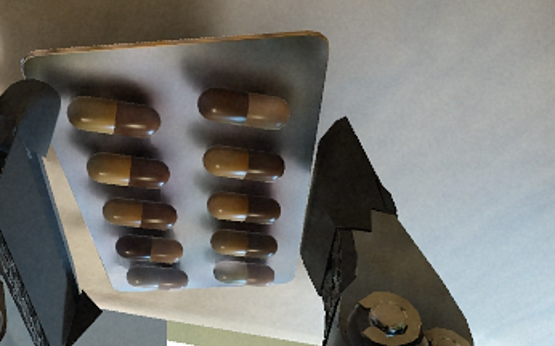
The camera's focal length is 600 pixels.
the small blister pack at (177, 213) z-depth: 145mm
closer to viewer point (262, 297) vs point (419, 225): point (419, 225)
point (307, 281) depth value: 249mm
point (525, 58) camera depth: 158mm
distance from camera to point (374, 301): 87mm
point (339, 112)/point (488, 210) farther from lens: point (488, 210)
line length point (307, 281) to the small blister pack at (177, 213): 115mm
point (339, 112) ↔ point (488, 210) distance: 80mm
